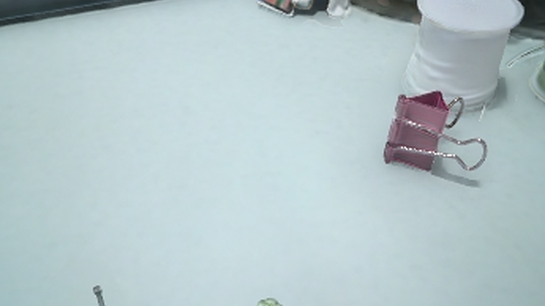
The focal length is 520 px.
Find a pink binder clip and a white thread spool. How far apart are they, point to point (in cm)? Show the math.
Pink binder clip: at (406, 144), depth ~ 22.8 cm
White thread spool: at (451, 14), depth ~ 23.9 cm
Gap across the image ~ 6.5 cm
Depth gap = 23.9 - 22.8 = 1.1 cm
Straight-line distance = sqrt(gap across the image**2 + depth gap**2) = sqrt(6.5**2 + 1.1**2) = 6.6 cm
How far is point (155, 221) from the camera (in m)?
0.211
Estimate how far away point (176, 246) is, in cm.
20.2
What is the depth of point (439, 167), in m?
0.235
